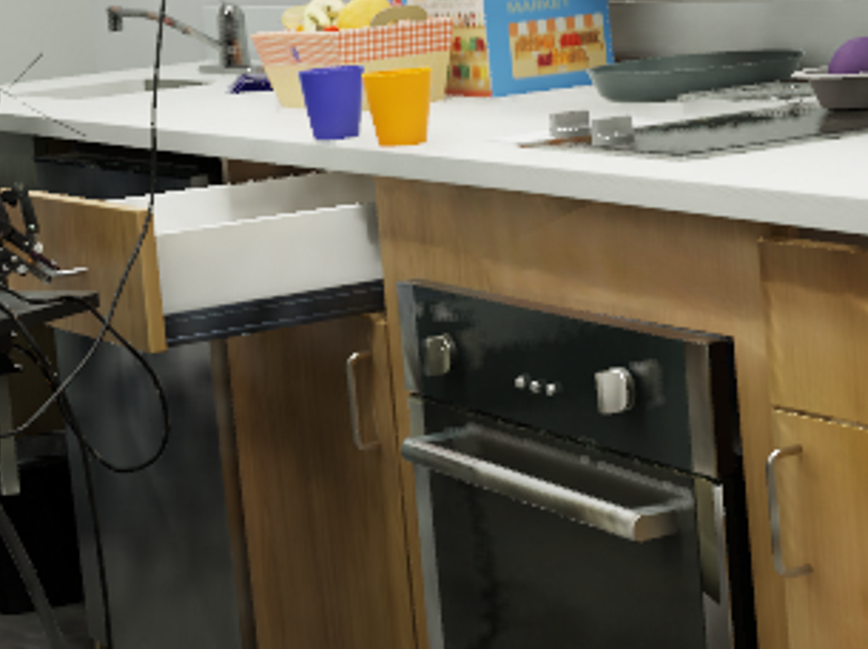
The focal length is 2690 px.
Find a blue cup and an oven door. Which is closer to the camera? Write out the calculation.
Blue cup: pixel (342, 89), depth ≈ 297.2 cm
Oven door: pixel (610, 616), depth ≈ 249.2 cm
Depths: 249.2 < 297.2
Closer: oven door
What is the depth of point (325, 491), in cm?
310.1
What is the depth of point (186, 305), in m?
2.833
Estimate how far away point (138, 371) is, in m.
3.554
